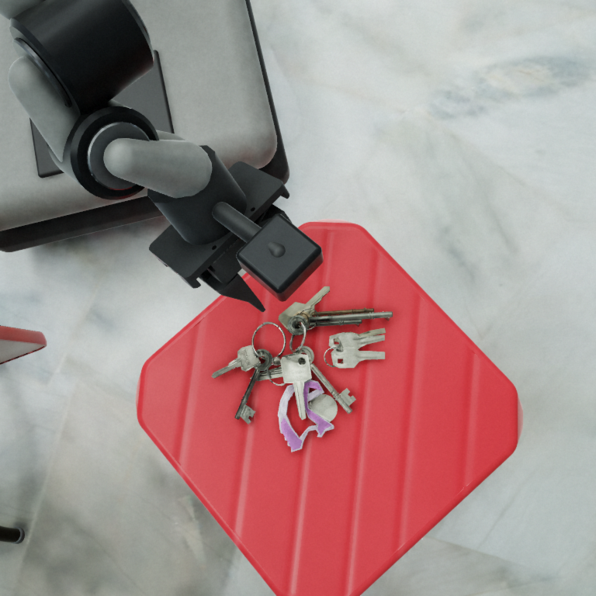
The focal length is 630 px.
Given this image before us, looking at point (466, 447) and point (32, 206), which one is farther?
point (32, 206)

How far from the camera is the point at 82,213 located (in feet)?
3.179

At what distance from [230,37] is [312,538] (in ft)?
2.273

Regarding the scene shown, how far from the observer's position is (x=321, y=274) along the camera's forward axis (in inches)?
23.15

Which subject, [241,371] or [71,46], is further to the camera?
[241,371]

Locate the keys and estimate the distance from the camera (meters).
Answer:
(292,320), 0.571 meters

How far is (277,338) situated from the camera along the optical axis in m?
0.580

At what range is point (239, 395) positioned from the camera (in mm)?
573

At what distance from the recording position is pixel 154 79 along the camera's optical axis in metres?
0.896

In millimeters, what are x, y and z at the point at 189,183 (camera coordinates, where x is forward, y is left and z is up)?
(416, 71, 75)

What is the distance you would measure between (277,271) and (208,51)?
2.019 ft

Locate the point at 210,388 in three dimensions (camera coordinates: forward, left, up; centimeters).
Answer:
(57.6, 8.0, -8.2)

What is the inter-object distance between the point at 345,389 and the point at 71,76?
33.6 centimetres

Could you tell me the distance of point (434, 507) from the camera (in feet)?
1.784

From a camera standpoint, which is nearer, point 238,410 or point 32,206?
point 238,410

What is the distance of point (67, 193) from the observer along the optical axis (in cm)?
89.6

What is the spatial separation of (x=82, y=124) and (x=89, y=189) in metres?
0.039

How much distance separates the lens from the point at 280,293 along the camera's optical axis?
0.401 meters
